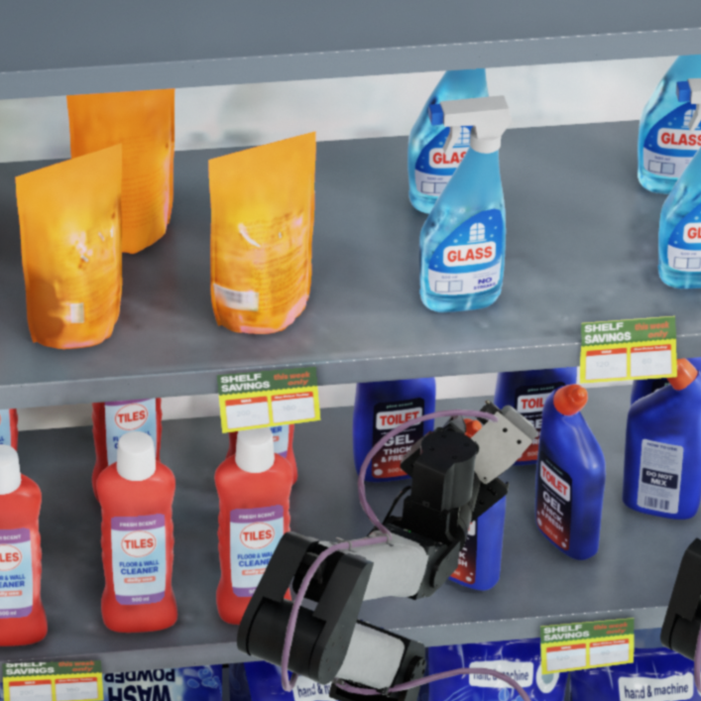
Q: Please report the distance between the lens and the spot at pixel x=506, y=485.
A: 3.92m, roughly.
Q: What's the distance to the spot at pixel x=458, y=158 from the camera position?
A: Depth: 3.96m.
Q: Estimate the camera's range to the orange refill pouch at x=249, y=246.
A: Maybe 3.78m.
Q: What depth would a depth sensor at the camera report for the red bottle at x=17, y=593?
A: It's about 3.99m away.
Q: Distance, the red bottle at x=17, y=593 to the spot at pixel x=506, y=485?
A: The distance is about 0.54m.
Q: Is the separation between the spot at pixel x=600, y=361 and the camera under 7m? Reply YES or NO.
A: YES
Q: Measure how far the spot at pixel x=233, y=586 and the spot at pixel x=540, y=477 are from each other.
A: My estimate is 0.37m.
